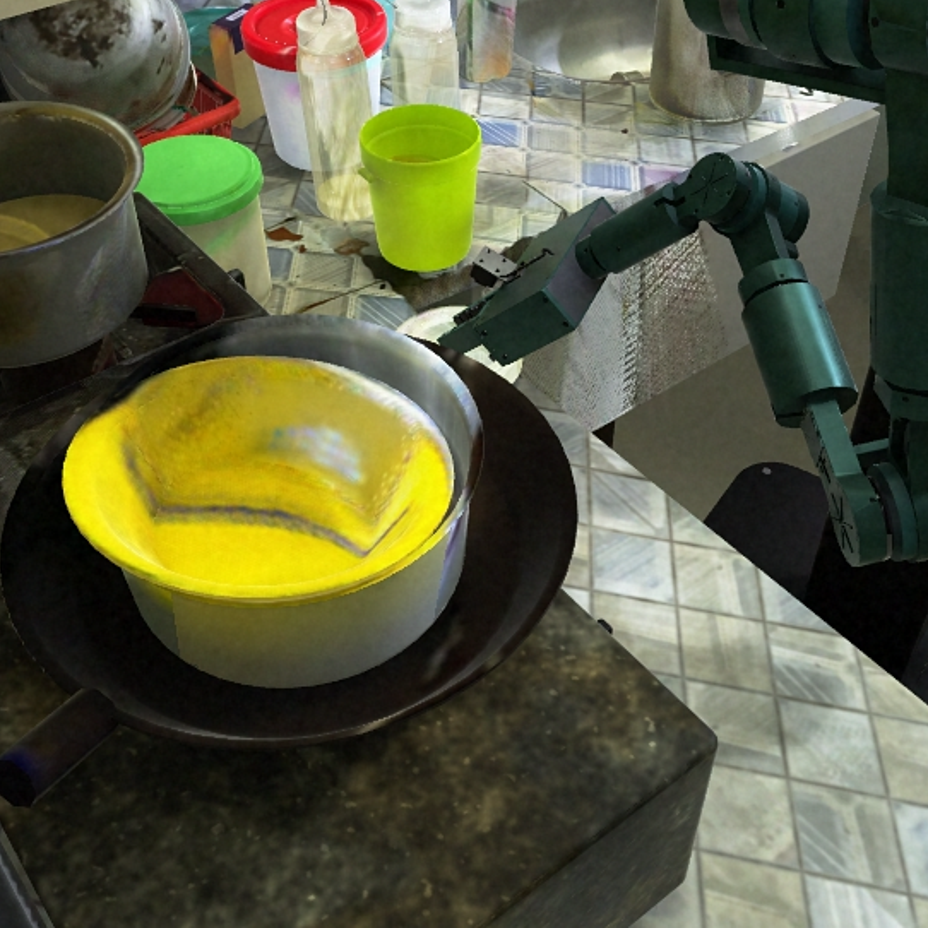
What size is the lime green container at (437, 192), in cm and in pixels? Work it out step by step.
True size ≈ 17.3 cm
Opposite edges: (415, 270), (422, 104)
Size in the image = sqrt((422 - 415)^2 + (270 - 104)^2) = 166 px
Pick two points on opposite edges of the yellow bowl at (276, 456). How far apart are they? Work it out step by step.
True size ≈ 19.6 cm
Opposite edges: (63, 478), (453, 478)
Size in the image = 453 - 63 = 390 px
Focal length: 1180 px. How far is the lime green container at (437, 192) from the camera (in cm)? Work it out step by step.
Distance = focal length * true size / size in the image = 1180 * 17.3 / 166 = 123.0 cm
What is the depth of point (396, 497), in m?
0.645
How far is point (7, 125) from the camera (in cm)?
89.6
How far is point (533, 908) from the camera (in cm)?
58.3
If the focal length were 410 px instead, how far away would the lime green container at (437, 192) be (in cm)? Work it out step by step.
Distance = focal length * true size / size in the image = 410 * 17.3 / 166 = 42.7 cm
